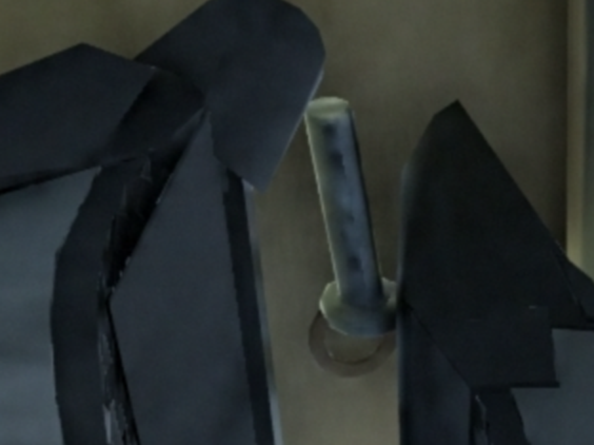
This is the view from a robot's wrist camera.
What depth does the camera see the metal fastener seen at (349, 213) at in millimetres? Digits only.
127
How far is the ring seen at (341, 371) away from the metal fastener seen at (349, 213) in millimetres? Digits only.
36
Which is farther from the spot the photo was taken from, the ring seen at (341, 371) or pixel (554, 303)?
ring seen at (341, 371)
Can you tell how far pixel (170, 204) is from the camera in millimetres? Digits only.
92
Out of pixel (155, 348) and pixel (591, 238), which is closer in?
pixel (155, 348)
